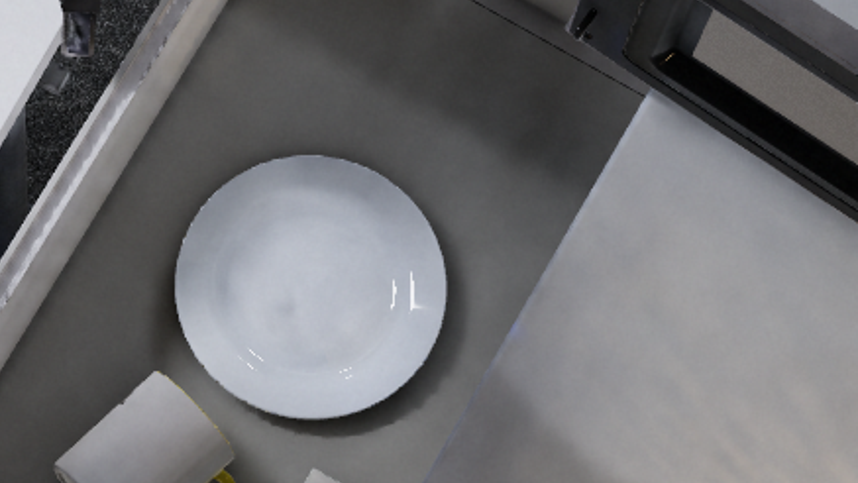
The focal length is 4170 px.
**What's the actual width of the white plate at <332, 313>? A rough figure will do.**
The real-world width of the white plate at <332, 313> is close to 0.2 metres.

**the microwave at <798, 52> or the white plate at <332, 313> nearer to camera**
Of the two, the microwave at <798, 52> and the white plate at <332, 313>, the one nearest the camera is the microwave.

**please estimate depth for the mug at <169, 448>
A rough figure will do.**
The distance from the camera to the mug at <169, 448> is 2.8 metres.

